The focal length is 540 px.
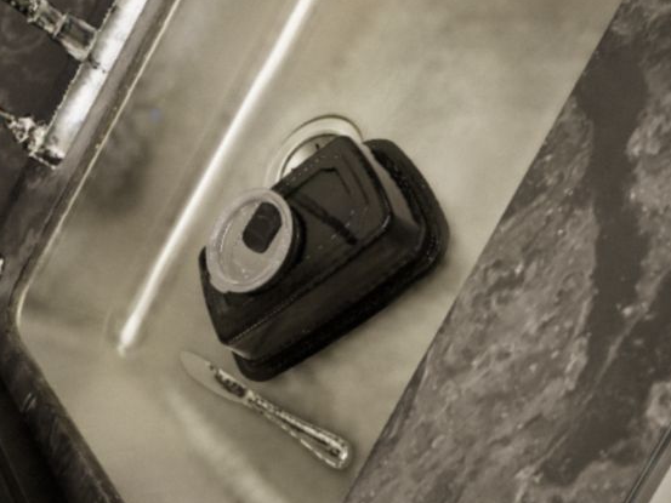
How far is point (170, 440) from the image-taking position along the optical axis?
46.1 cm

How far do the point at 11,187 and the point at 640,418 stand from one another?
59.7 cm

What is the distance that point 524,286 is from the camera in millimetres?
223

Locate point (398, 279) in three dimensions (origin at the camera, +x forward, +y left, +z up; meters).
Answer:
(0.422, -0.047, -0.022)

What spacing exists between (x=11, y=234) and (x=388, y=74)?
0.403 metres

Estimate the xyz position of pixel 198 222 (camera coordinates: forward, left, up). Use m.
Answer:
(0.581, 0.151, 0.031)

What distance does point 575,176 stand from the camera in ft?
0.746

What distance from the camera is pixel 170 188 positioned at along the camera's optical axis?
56.7 centimetres

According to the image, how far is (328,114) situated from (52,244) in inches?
11.64

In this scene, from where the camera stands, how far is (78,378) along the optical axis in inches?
18.44

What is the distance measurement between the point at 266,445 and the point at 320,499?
0.067 metres

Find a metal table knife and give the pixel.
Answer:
(328,447)

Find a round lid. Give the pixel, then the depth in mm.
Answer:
(245, 243), 447 mm

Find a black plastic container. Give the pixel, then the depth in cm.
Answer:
(343,283), 41.2 cm

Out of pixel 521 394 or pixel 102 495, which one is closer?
pixel 521 394

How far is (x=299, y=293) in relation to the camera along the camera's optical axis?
1.345ft

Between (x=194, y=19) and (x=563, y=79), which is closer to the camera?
(x=563, y=79)

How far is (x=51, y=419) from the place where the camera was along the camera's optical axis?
1.234 feet

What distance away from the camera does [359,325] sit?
432 millimetres

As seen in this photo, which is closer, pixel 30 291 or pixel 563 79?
pixel 563 79
